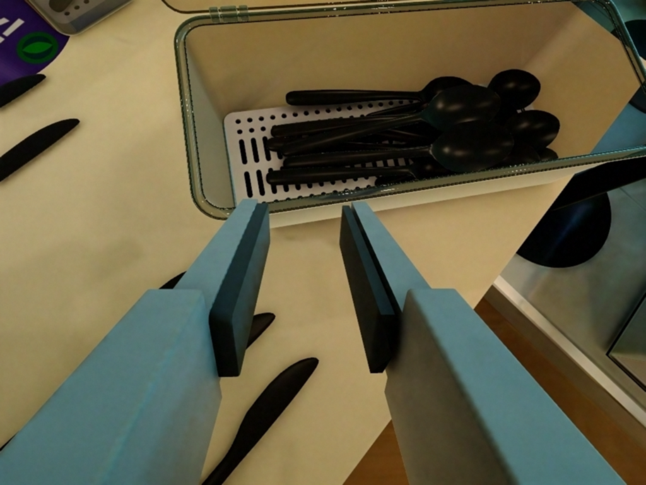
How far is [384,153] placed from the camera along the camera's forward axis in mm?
178

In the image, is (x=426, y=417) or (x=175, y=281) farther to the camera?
(x=175, y=281)

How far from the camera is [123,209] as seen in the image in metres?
0.186

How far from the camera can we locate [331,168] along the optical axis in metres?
0.183

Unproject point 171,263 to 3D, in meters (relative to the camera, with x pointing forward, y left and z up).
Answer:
(0.182, 0.098, -0.014)

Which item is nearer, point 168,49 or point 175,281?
point 175,281

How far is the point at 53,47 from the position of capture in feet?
0.671

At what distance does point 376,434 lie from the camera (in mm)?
173

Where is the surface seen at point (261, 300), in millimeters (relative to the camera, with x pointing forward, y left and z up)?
(183, 40, -38)

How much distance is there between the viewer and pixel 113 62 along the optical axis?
20.7cm

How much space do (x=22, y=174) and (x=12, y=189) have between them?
0.036 feet

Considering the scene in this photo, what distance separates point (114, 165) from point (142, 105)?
0.158 ft

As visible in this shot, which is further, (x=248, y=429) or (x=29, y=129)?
(x=29, y=129)

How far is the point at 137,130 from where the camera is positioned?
198mm

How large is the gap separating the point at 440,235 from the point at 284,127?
0.439 ft

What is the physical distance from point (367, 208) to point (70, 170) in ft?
0.711

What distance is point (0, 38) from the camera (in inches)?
7.95
